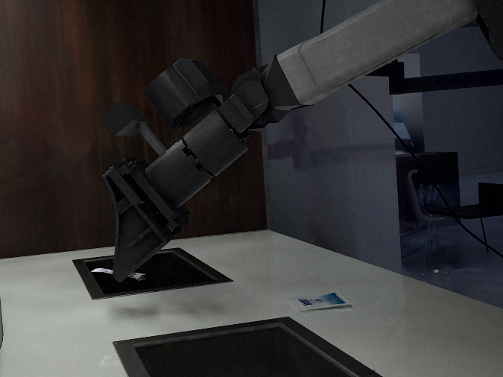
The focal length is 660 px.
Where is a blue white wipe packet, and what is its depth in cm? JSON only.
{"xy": [322, 301], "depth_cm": 72.5}
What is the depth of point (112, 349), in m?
0.628
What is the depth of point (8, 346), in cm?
66.1
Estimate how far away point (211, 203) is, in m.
1.245
